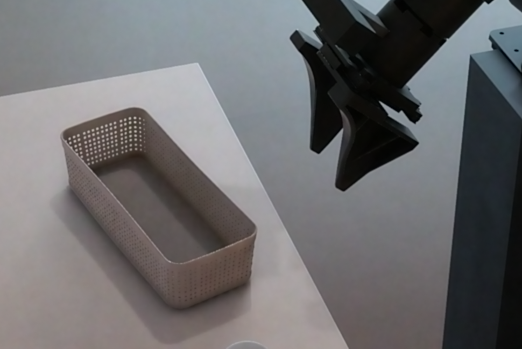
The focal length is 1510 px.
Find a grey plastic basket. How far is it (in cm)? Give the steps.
Position in the image: (128, 199)
Endpoints: (113, 242), (199, 167)
Size in pixels = sqrt((199 - 113)**2 + (242 - 167)**2) = 114 px
Physical size ~ 10.9 cm
Distance from the camera = focal length * physical size / size in pixels = 1510 * 10.9 / 114 = 144.4 cm
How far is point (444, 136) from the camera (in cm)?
293.6
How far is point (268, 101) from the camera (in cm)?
301.5
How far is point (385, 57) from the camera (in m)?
1.205
